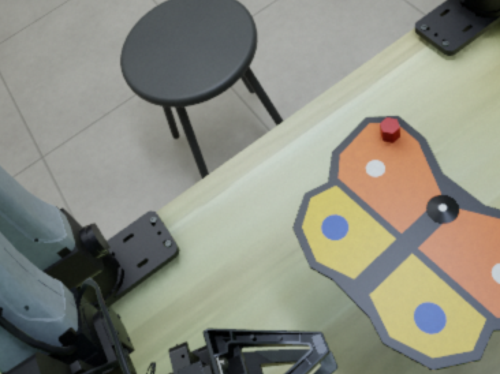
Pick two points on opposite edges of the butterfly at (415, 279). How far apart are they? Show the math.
Actual size ≈ 12.9 cm
Opposite edges: (377, 332), (475, 198)
Size in the image = √((475 − 377)² + (332 − 198)²) = 166 px
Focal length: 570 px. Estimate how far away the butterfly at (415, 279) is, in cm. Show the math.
Distance = focal length × actual size / size in the image = 570 × 12.9 / 166 = 44.3 cm
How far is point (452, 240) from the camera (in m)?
0.43
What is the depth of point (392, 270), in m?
0.43
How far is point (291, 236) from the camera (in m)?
0.67
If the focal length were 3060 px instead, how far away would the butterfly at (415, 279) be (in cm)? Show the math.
Distance = focal length × actual size / size in the image = 3060 × 12.9 / 166 = 237.8 cm
